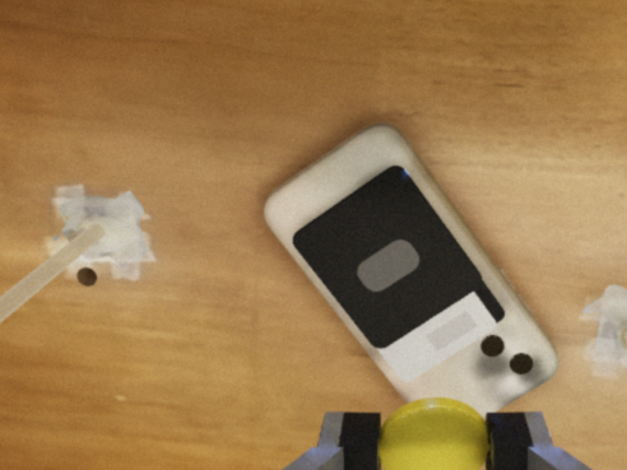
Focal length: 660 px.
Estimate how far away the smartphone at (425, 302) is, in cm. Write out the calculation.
Actual span ~ 14.5 cm
Opposite edges: (320, 156), (501, 408)
Span in the image = sqrt((501 - 320)**2 + (408 - 156)**2) = 310 px
Distance from the camera = focal length * actual span / span in the image = 660 * 14.5 / 310 = 30.9 cm
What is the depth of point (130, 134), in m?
0.294
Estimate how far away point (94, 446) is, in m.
0.331
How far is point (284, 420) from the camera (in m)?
0.326
